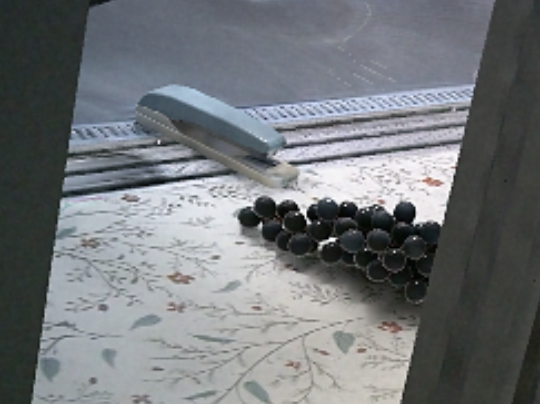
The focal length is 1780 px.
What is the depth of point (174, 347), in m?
1.270
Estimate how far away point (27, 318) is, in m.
0.466
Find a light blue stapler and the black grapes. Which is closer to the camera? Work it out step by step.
Light blue stapler: pixel (234, 145), depth ≈ 157.4 cm
Black grapes: pixel (392, 236), depth ≈ 140.2 cm
Depths: 140.2 < 157.4
Closer to the camera: black grapes
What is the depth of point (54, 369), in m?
1.206
